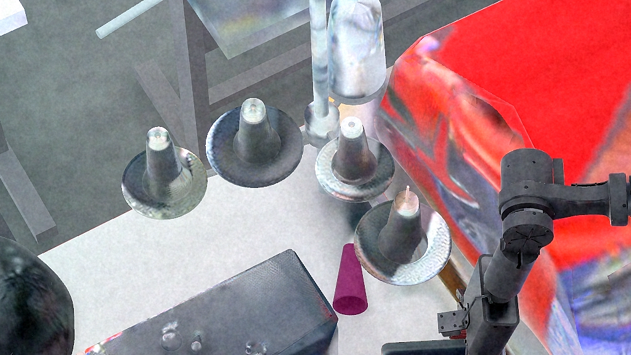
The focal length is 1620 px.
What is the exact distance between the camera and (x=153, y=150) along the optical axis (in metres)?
2.114

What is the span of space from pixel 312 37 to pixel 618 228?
451 mm

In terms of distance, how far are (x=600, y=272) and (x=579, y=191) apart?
0.737 feet

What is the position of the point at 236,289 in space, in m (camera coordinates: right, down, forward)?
(-0.099, 0.141, 2.033)

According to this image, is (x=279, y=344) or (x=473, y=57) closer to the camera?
(x=279, y=344)

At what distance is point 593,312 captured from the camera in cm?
203.5

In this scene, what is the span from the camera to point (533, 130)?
2069 millimetres

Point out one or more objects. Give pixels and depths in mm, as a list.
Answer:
- thread stand (327, 140): 2236 mm
- dark grey cone (158, 173): 2148 mm

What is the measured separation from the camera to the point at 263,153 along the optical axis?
218.5cm

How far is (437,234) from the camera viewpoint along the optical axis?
6.960 ft

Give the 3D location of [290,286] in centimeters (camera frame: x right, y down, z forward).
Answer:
(-3.1, 13.7, 203.5)

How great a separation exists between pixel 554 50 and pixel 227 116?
1.492 feet

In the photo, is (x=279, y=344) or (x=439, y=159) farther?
(x=439, y=159)

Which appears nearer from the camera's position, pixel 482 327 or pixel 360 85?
pixel 482 327

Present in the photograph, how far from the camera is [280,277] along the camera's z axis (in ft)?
6.699

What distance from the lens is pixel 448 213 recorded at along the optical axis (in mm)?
2283

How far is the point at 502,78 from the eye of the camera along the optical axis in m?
2.127

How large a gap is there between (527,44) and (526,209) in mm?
419
